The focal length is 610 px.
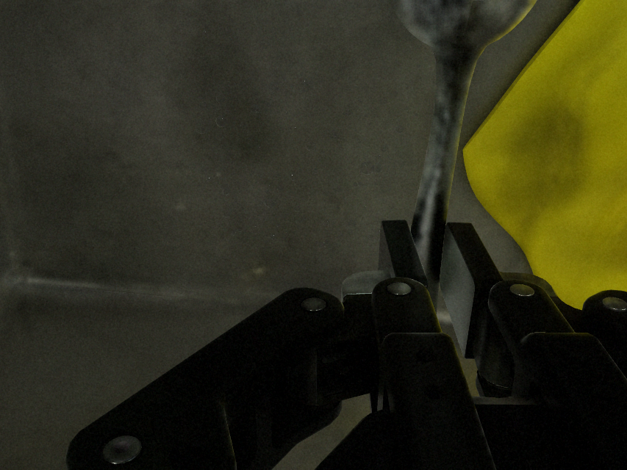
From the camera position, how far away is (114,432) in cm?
8.8

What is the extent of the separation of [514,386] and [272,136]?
183 mm

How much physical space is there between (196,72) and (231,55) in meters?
0.02

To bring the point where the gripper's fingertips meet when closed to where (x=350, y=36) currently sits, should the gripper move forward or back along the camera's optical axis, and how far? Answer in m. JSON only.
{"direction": "forward", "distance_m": 0.078}

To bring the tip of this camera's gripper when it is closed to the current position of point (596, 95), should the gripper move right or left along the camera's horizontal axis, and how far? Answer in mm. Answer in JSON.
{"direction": "right", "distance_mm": 88}

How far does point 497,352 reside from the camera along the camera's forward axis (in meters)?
0.13

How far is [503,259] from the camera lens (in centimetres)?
29.4

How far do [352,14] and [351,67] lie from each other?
2.1 cm

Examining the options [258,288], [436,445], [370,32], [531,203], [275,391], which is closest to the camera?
[436,445]

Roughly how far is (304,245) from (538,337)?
0.20 m

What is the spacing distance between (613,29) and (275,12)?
13.5cm

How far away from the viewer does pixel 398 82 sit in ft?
0.85

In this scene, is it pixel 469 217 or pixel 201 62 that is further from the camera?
pixel 469 217

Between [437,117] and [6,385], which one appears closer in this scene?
[437,117]

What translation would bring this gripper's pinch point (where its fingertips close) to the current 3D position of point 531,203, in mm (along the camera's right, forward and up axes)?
(69, 106, 19)

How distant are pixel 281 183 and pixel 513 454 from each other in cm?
20.7

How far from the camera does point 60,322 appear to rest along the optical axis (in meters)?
0.29

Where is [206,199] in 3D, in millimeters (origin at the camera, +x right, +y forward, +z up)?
(-50, 286, 17)

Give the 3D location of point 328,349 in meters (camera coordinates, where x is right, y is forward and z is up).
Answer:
(0.003, 0.119, -0.022)

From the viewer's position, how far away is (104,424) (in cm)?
9.0

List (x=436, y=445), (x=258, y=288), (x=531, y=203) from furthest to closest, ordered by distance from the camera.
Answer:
(x=258, y=288) → (x=531, y=203) → (x=436, y=445)

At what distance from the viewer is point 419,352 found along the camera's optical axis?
9.9 cm

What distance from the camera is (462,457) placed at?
0.259ft

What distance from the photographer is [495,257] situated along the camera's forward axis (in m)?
0.29

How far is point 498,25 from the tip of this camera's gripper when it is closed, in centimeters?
6.6

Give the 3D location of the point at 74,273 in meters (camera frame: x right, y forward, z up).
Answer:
(-0.118, 0.305, -0.019)

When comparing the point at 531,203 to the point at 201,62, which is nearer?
the point at 201,62
